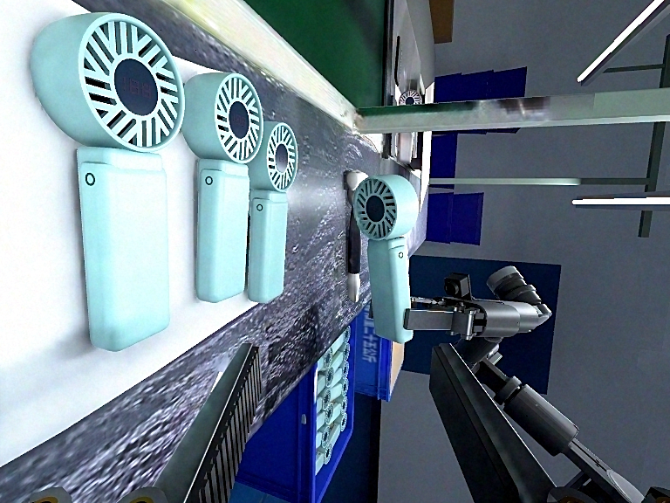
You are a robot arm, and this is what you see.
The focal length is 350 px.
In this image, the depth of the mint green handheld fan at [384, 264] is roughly 14 inches.
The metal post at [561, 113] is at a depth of 23 inches.
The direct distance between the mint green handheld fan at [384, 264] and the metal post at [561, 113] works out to 18 inches.
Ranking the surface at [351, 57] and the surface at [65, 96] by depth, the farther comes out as the surface at [351, 57].
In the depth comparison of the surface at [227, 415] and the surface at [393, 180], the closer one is the surface at [227, 415].
